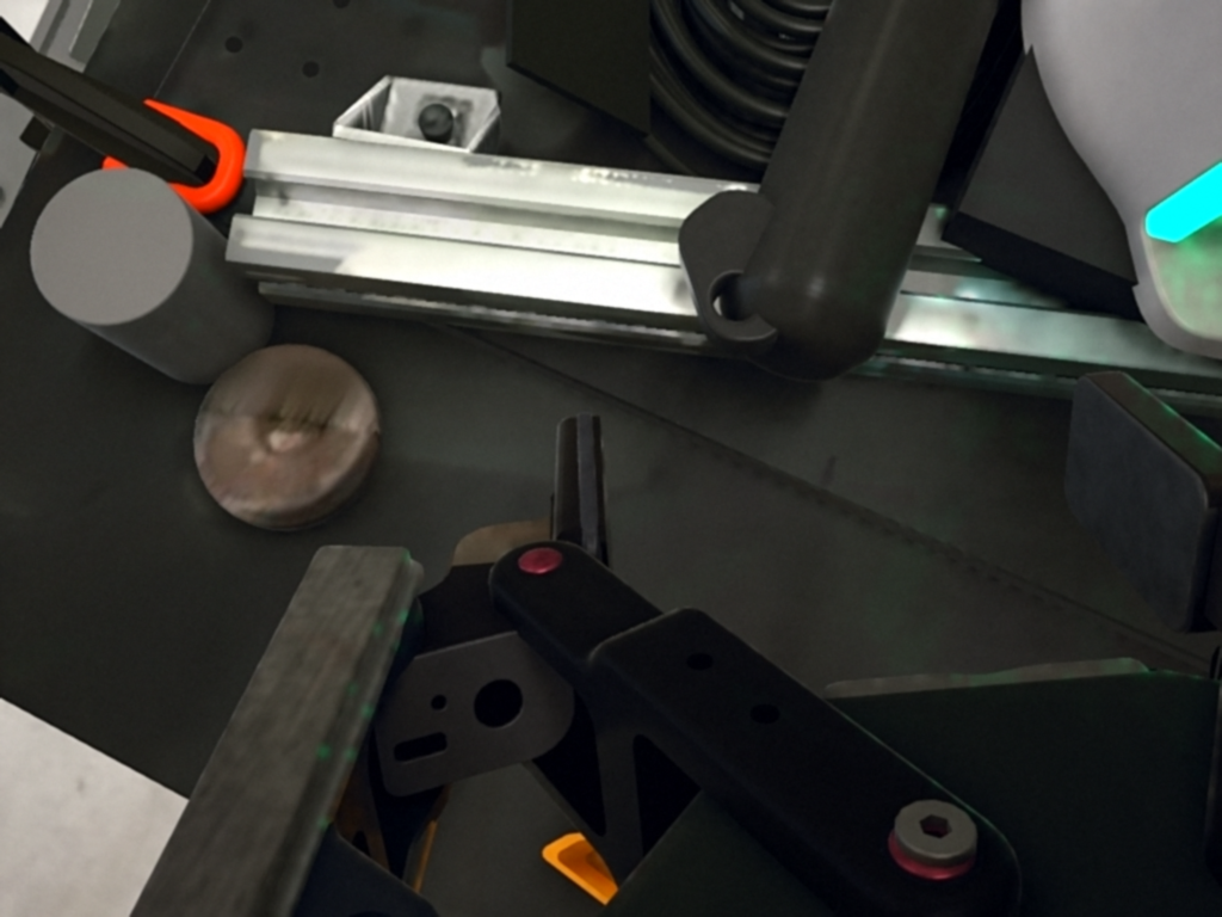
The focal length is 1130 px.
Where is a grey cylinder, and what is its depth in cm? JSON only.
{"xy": [90, 250], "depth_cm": 30.0}
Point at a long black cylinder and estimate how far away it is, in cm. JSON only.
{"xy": [794, 238], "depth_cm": 25.6}
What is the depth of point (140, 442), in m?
0.36
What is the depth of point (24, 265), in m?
0.37
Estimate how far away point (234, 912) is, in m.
0.08
